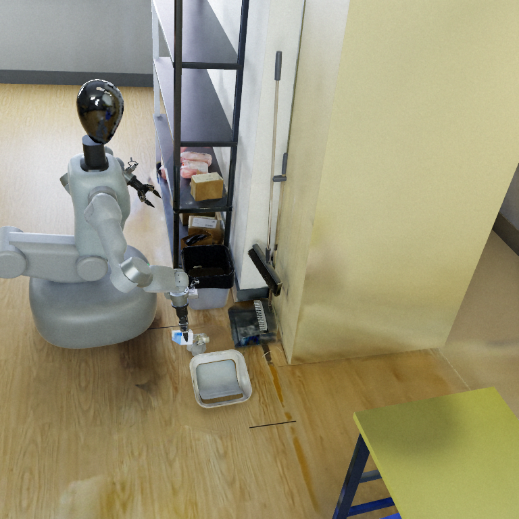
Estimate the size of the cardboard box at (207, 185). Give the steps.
Real size ≈ 15.9 cm
Edges: (191, 188), (222, 184)
Size in the image = √((222 - 191)² + (188 - 184)²) = 31 px
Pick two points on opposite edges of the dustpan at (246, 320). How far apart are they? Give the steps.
Real size ≈ 22.8 cm
Edges: (230, 323), (274, 316)
Size in the image = √((274 - 230)² + (323 - 316)²) = 45 px
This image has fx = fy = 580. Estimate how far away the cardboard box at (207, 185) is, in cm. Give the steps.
Distance from the camera = focal length · real size / size in the image = 580 · 15.9 / 31 = 297.5 cm
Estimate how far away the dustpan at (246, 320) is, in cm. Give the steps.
Distance from the camera = focal length · real size / size in the image = 580 · 22.8 / 45 = 293.9 cm
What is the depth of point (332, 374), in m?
2.663
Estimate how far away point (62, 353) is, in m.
2.618
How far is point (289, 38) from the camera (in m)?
2.130
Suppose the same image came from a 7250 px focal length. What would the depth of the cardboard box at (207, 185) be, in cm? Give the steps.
Distance from the camera = focal length · real size / size in the image = 7250 · 15.9 / 31 = 3718.5 cm
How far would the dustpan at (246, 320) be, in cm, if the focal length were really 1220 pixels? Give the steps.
Distance from the camera = focal length · real size / size in the image = 1220 · 22.8 / 45 = 618.1 cm
